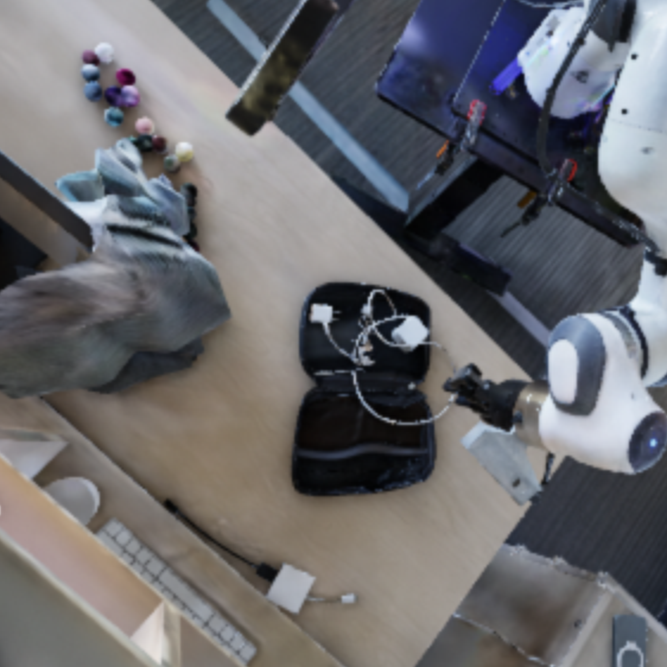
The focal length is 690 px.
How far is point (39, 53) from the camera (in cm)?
104.7
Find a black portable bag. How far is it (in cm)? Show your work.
Pixel: (333, 464)
Edges: (364, 283), (364, 493)
Apparent size = 493 − 283 = 210 px
True size ≈ 33.6 cm
Distance = focal length × true size ÷ apparent size = 690 × 33.6 ÷ 210 = 110.4 cm
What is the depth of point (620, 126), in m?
0.670
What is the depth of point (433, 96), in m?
1.248
